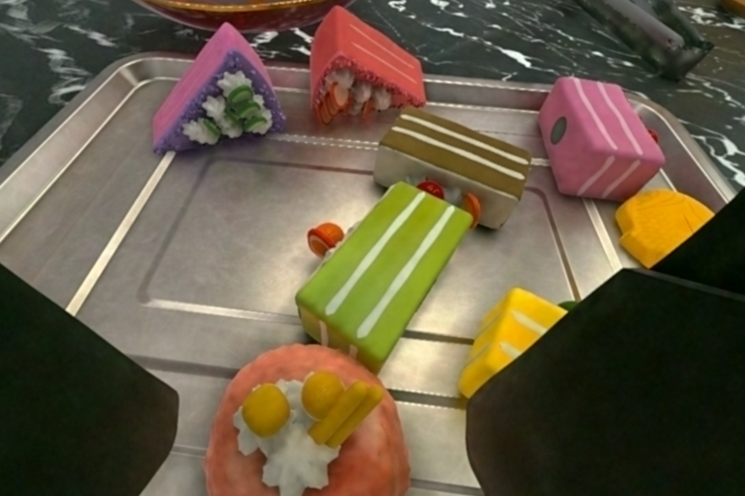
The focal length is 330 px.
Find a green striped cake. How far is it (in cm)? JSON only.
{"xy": [361, 271], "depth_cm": 10.5}
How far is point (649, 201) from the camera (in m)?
0.147
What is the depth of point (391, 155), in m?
0.148
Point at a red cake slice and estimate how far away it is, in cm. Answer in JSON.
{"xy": [358, 84], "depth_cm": 17.7}
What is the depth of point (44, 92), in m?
0.212
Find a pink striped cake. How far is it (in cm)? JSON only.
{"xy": [579, 122], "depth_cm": 15.8}
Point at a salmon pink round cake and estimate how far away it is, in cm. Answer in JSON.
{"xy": [280, 420], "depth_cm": 6.6}
